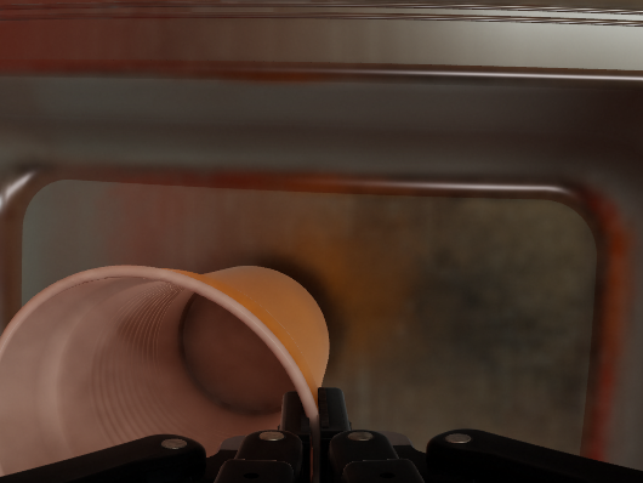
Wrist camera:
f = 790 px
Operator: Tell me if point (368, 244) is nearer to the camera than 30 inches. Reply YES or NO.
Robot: YES
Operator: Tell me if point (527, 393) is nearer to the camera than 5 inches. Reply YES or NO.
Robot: NO
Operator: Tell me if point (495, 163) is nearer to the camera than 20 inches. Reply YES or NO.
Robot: YES
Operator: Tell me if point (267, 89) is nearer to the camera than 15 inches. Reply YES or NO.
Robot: YES
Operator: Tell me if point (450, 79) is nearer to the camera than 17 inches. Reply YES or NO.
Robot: YES
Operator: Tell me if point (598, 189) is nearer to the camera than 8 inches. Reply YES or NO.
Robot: NO
